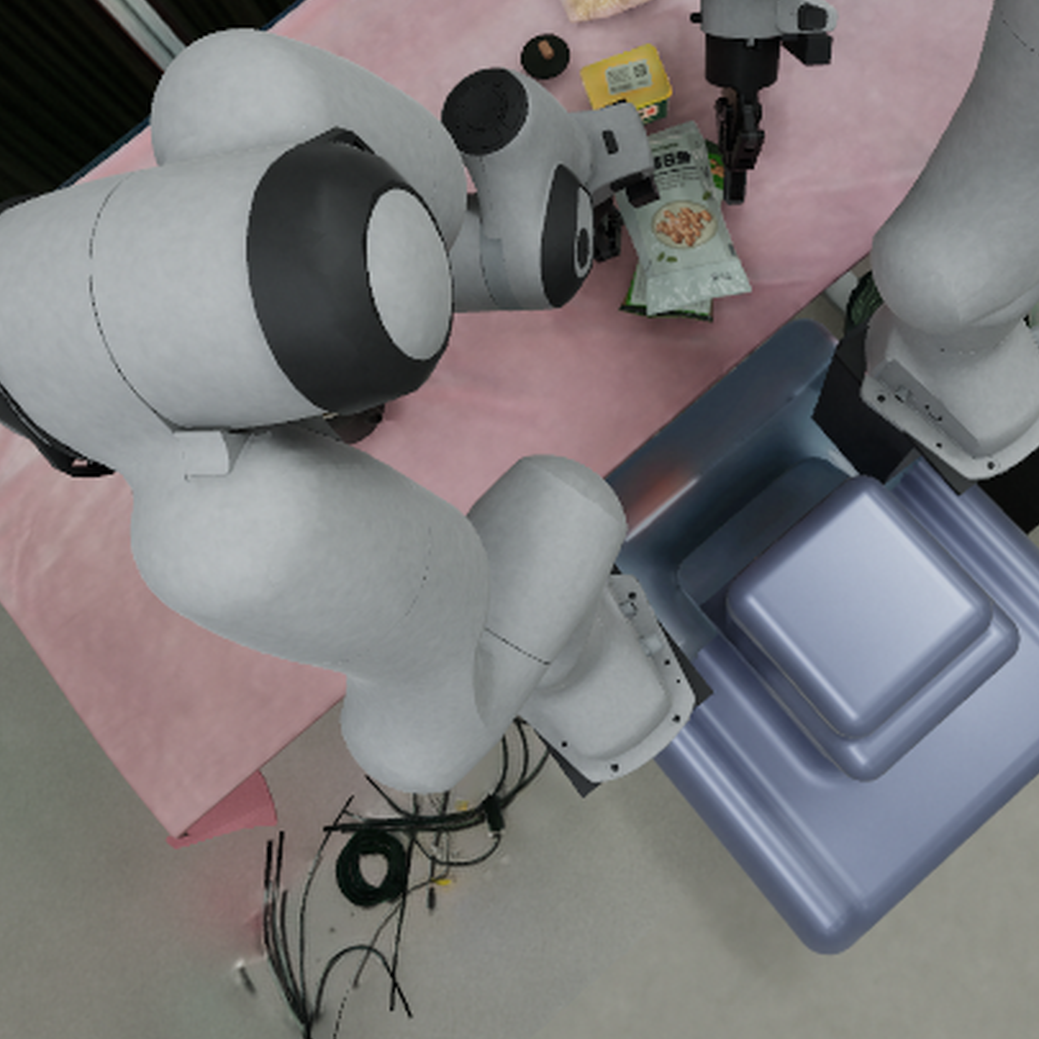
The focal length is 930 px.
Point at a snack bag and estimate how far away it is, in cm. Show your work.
Pixel: (681, 250)
Opposite edges: (629, 231), (720, 206)
Span in pixels = sqrt((720 - 629)**2 + (231 - 206)**2) = 94 px
Real span ~ 10.6 cm
Distance = focal length * real span / span in pixels = 930 * 10.6 / 94 = 104.9 cm
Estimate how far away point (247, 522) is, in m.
0.379
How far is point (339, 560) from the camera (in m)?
0.407
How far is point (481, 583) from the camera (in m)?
0.524
